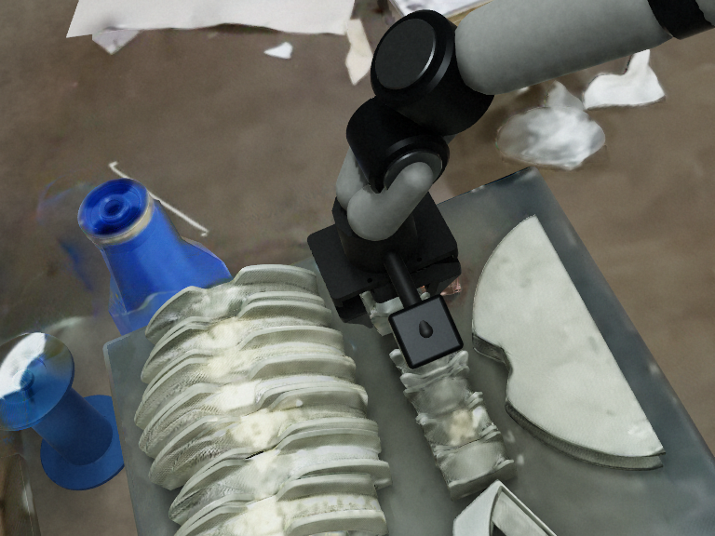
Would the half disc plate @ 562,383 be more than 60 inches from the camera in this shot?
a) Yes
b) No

b

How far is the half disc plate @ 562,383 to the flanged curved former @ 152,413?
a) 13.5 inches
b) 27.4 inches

a

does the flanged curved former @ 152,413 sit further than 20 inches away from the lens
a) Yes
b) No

a

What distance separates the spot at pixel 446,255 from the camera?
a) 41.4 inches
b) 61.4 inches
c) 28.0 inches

c

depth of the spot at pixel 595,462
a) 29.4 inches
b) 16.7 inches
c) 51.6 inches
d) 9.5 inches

a

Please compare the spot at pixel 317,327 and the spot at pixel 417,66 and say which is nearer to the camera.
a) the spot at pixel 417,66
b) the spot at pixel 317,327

a

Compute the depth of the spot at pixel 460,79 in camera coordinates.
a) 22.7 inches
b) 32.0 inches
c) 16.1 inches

a

